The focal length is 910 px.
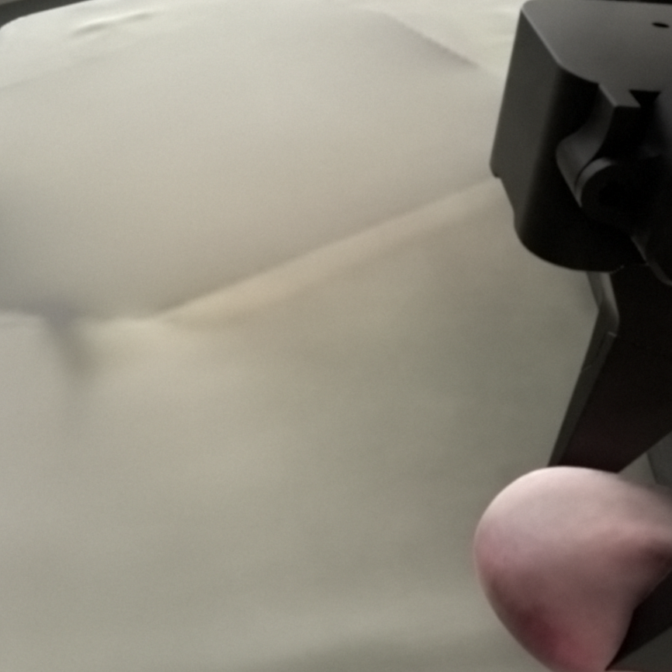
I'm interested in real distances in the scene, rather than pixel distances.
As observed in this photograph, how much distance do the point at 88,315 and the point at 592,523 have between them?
313mm

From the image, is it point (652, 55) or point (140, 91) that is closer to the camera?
point (652, 55)

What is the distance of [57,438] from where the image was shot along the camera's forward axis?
0.390 m

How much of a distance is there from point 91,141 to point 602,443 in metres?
0.466

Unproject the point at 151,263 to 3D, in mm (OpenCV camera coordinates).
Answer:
(-98, -38, 484)

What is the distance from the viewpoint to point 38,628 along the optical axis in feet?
1.031

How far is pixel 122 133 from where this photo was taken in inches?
24.22

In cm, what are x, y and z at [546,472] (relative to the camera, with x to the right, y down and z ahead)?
(5.4, 3.5, 23.5)

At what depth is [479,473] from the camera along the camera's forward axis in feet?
1.089

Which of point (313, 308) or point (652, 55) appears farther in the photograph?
point (313, 308)

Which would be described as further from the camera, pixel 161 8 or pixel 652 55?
pixel 161 8

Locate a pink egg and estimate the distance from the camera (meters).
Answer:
(573, 594), 0.203 meters

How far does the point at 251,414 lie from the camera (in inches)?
14.91

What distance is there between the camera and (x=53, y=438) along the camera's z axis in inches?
15.34

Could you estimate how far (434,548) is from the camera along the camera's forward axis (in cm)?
31.1

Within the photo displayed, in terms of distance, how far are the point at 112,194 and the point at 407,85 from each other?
0.199 metres

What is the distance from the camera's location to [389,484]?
1.102 ft

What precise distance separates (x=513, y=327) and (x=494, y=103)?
0.209 meters
